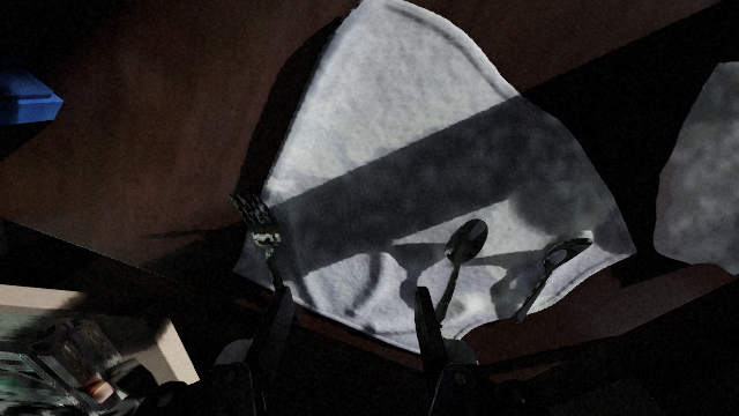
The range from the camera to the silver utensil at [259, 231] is 20 cm.
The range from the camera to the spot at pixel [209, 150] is 17 cm.
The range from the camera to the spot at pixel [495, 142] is 16 cm.
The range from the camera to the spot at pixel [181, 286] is 134 cm.
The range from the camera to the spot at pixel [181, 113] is 16 cm.
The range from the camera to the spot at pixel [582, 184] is 17 cm.
